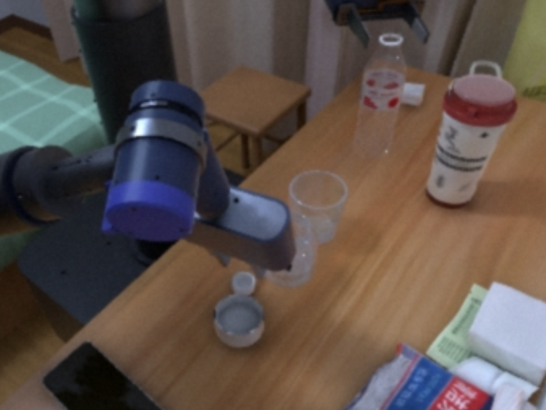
Camera distance of the black phone at [85, 397]?
(1) 14.7 centimetres (2) 35.4 centimetres (3) 22.8 centimetres (4) 54.9 centimetres
(4)
What's the range from the camera to the white tissue pack at [506, 342]?
(1) 58.9 centimetres (2) 138.8 centimetres (3) 90.4 centimetres
(1)
What's the distance to the spot at pixel [368, 371] from the camera position?
(1) 86.4 centimetres (2) 59.9 centimetres (3) 124.6 centimetres
(2)
What is the depth value of the spot at pixel [323, 52]?
(1) 168.3 centimetres (2) 44.6 centimetres (3) 108.1 centimetres (4) 69.5 centimetres
(1)
Would you say the spot at pixel [157, 224] is behind the spot at pixel [109, 290], depth-wise, from the camera's view?
(1) No (2) Yes
(1)
Estimate the depth separation of the spot at pixel [315, 59] relative to the spot at pixel [130, 222].
(1) 295.2 centimetres (2) 143.1 centimetres
(2)
How far is the white tissue pack at [506, 342] away from the black phone at [85, 397]?
(1) 77.1 centimetres (2) 47.6 centimetres
(2)
Need depth of the spot at pixel [428, 269] from the camera.
(1) 47.4 centimetres (2) 70.9 centimetres
(2)
